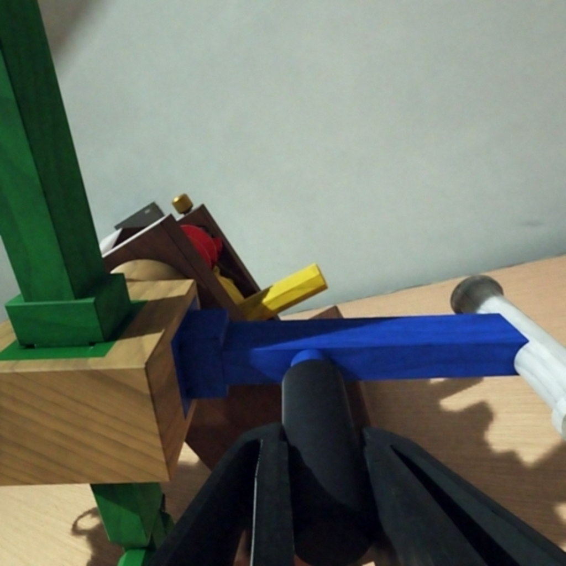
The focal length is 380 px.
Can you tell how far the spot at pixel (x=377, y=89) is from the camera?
Depth: 0.274 metres.

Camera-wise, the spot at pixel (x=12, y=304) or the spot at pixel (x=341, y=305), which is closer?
Going with the spot at pixel (x=12, y=304).

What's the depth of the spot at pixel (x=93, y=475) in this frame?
It's 0.074 metres away.

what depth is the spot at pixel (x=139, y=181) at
Close to 0.431 metres.

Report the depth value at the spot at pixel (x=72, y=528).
It's roughly 0.324 metres from the lens.

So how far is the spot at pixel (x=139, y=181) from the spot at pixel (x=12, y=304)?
~0.399 metres

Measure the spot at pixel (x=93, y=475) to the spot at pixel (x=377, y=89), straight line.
~0.289 metres

